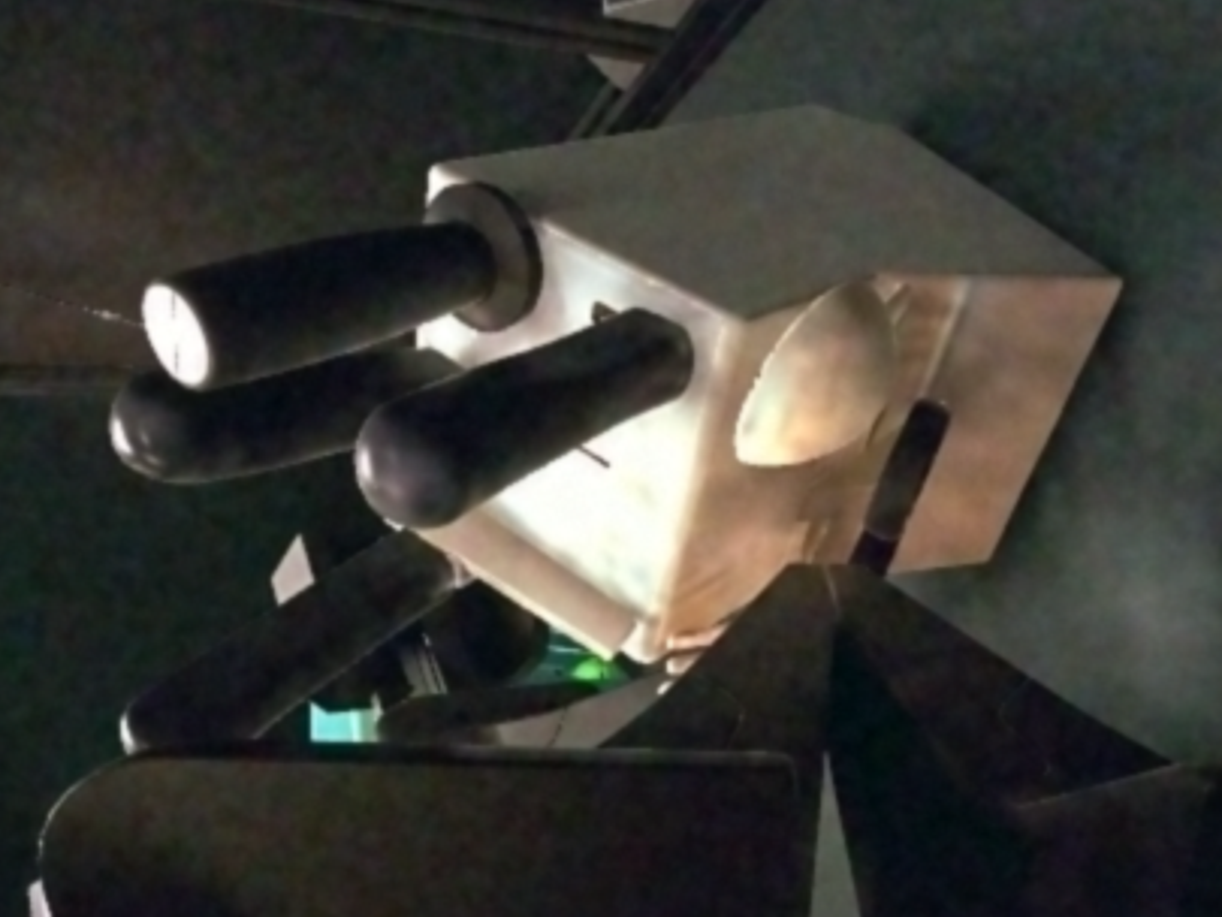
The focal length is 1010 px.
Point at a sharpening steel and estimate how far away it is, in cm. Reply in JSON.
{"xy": [493, 260], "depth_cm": 15.7}
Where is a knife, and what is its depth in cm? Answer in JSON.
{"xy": [435, 469], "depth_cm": 10.9}
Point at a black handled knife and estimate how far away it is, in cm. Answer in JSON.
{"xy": [312, 647], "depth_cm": 16.1}
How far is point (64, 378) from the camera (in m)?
0.776
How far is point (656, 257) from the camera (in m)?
0.156
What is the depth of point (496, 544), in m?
0.186
